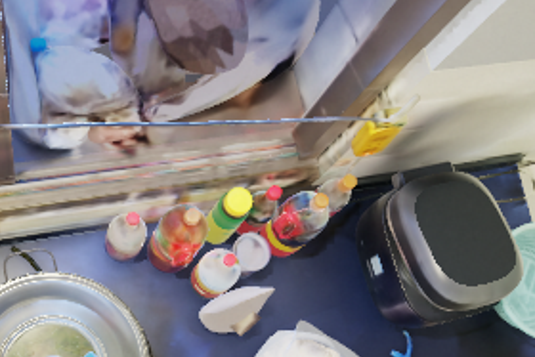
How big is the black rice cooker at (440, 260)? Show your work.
Physical span ≈ 34.0 cm
Opposite edges: (409, 168), (460, 318)
Span in pixels = √((460 − 409)² + (318 − 168)²) = 158 px
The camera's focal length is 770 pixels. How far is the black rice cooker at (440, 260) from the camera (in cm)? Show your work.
Distance from the camera = focal length × physical span / span in pixels = 770 × 34.0 / 158 = 165.7 cm
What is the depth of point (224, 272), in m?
1.519
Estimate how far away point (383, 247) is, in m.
1.650
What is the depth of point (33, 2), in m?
1.459
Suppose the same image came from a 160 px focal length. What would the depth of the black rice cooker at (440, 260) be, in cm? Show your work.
Distance from the camera = focal length × physical span / span in pixels = 160 × 34.0 / 158 = 34.4 cm
